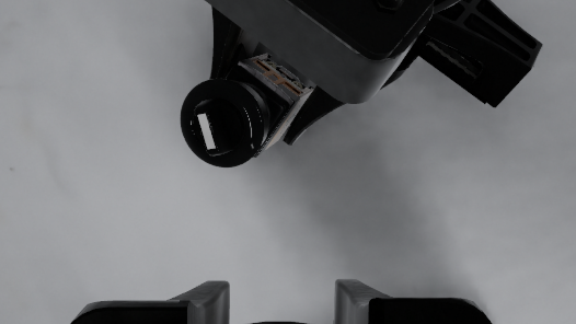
Input: Need to align with the black rotary knob switch at x=261, y=90: what's my horizontal and vertical correction? Reply in plain English.
Output: Shift 1 cm left and 7 cm up.
Input: Is the point at x=184, y=216 to the gripper's left or to its right? Reply in plain English.
Output: Pretty sure it's left.
Input: how much do we translate the arm in the plane normal to the approach direction to target the point at x=312, y=161
Reply in plain English.
Output: Shift 2 cm right and 3 cm up.
Input: How far is it, along the gripper's heading, from the fingertips to the black rotary knob switch at x=261, y=90? Reply in plain English.
Output: The black rotary knob switch at x=261, y=90 is 7 cm ahead.
Input: how far forward along the gripper's axis is the point at x=312, y=161 relative to the finger tips
Reply in plain English.
Output: Around 11 cm forward.
